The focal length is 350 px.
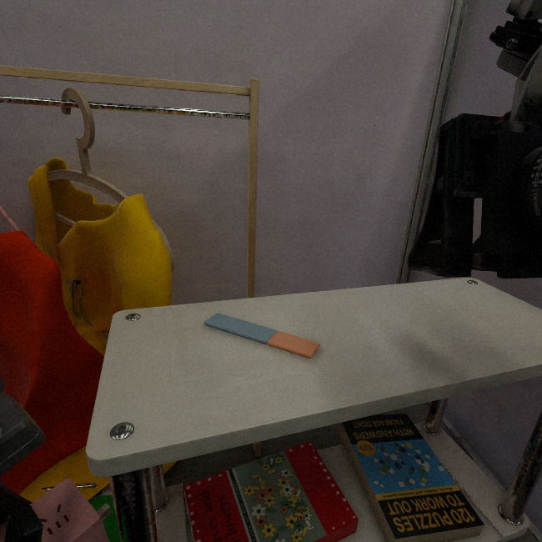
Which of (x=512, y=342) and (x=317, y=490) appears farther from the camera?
(x=317, y=490)

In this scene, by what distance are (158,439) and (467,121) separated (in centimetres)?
27.9

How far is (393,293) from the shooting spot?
1.511 feet

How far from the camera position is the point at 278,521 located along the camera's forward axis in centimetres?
43.4

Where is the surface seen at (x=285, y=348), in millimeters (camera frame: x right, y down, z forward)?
(14, 72, 324)

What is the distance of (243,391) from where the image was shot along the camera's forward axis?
0.27m

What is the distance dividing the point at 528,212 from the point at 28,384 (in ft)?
1.89

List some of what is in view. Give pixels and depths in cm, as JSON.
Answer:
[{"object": "beige clothes hanger", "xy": [86, 168], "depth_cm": 54.3}, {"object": "red book", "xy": [273, 501], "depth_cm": 45.7}]

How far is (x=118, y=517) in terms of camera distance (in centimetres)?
24.8

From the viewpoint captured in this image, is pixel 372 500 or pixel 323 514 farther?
pixel 372 500

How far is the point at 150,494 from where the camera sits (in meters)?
0.26

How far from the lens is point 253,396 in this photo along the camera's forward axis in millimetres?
268

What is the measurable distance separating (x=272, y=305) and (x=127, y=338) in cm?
15.8

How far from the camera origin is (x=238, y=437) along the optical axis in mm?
239

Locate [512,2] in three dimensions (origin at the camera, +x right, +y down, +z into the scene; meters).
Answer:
(0.138, -0.153, 0.200)

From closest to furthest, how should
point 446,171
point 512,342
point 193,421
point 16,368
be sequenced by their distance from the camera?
point 446,171
point 193,421
point 512,342
point 16,368

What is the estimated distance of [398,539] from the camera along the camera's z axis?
41.2 cm

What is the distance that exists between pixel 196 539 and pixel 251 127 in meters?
0.55
